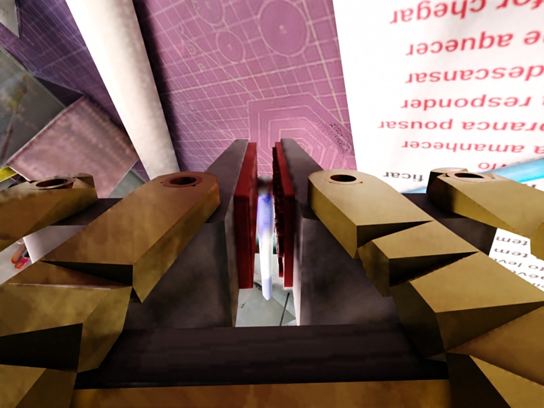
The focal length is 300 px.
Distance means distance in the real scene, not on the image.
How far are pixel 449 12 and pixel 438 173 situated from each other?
10.1 centimetres

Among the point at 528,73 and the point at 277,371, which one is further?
the point at 528,73

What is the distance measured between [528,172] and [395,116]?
6.8 cm

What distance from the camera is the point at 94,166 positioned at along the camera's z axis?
309mm

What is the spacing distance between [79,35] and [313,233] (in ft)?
0.920

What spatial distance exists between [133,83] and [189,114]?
0.171 ft

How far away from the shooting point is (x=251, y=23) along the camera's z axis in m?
0.158

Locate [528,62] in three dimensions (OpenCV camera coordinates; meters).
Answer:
(0.099, -0.055, 0.114)

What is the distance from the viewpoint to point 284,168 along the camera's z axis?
72mm

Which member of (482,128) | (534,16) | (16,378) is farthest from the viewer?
(482,128)

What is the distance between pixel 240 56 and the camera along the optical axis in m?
0.179

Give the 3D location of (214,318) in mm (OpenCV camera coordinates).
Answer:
(-9, 19, 49)

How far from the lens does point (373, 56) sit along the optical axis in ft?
0.446

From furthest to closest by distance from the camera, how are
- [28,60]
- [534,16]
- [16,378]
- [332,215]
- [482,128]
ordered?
[28,60] → [482,128] → [534,16] → [332,215] → [16,378]

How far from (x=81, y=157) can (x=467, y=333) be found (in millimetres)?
353

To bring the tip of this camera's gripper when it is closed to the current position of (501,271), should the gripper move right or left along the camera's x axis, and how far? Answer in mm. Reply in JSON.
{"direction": "right", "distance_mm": 21}

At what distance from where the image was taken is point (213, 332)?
24mm

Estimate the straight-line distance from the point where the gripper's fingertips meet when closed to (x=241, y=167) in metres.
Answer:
0.036

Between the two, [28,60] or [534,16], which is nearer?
[534,16]

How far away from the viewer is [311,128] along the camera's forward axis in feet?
0.660

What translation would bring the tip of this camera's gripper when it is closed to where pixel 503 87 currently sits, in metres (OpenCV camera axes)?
(0.100, -0.038, 0.016)

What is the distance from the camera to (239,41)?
170 mm

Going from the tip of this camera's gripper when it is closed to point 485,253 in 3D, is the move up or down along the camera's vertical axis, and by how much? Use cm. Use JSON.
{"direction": "down", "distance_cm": 1.9}

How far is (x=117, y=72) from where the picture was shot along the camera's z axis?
0.647 feet

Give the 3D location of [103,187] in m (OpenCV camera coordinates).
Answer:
(-0.180, -0.018, 0.316)

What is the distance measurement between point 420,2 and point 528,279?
8.67 inches

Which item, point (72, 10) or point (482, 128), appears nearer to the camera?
point (482, 128)
